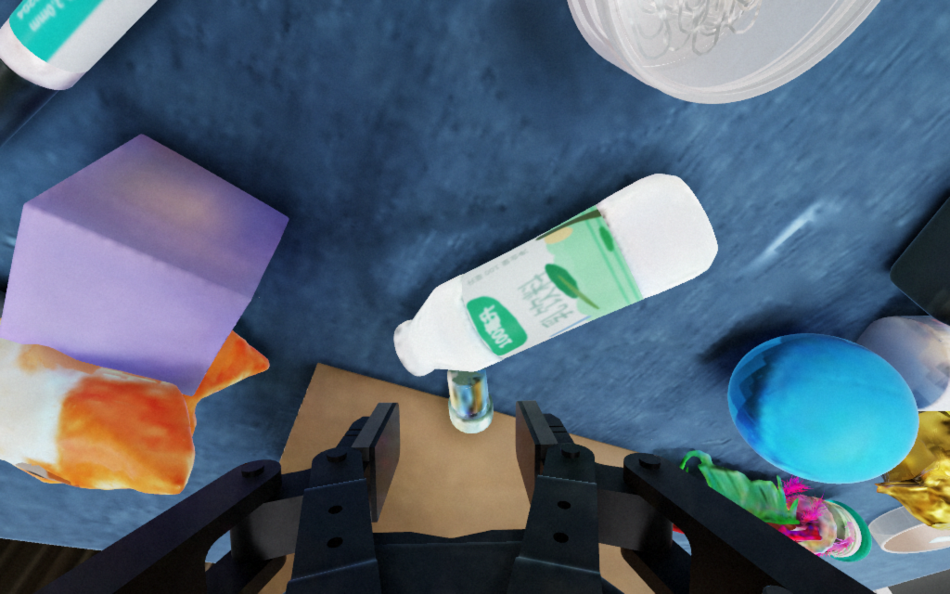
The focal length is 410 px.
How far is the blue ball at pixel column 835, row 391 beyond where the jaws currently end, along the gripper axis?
around 0.9 centimeters
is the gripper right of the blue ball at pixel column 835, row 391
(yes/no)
no
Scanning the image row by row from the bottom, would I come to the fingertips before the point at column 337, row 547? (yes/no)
no
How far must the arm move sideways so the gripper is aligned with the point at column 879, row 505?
34.0 centimeters right
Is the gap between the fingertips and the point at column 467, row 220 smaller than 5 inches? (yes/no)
yes
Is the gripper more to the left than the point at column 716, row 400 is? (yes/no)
yes
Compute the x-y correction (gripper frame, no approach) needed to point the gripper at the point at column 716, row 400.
14.6 centimeters right and 2.0 centimeters down
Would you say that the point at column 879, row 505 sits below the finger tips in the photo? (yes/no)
yes
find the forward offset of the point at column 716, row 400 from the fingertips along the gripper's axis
around 8.1 centimeters
